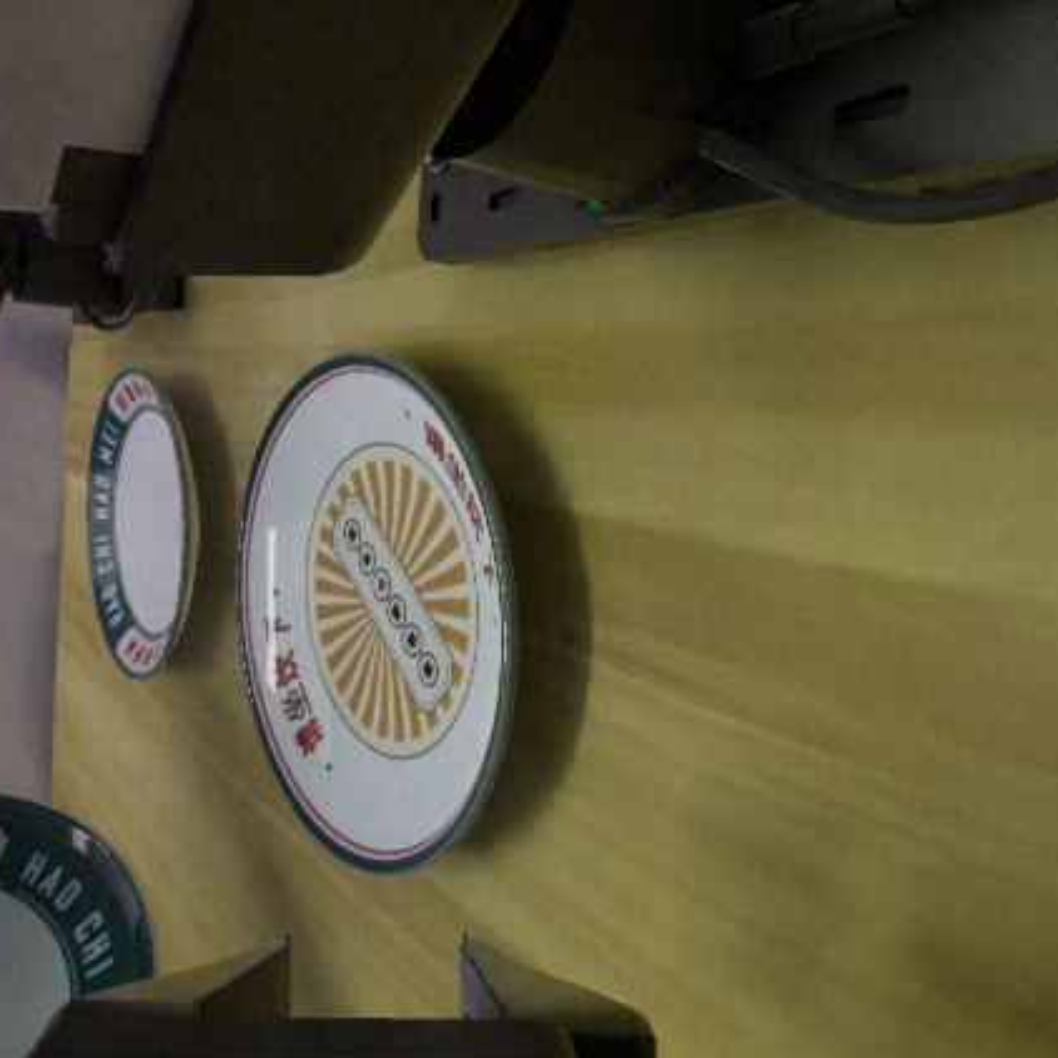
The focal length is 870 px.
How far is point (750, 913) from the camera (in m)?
0.21
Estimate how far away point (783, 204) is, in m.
0.19
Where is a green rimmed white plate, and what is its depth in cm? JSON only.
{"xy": [154, 522], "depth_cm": 54.2}
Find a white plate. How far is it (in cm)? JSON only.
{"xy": [344, 510], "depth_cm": 35.6}
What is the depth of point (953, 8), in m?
0.16
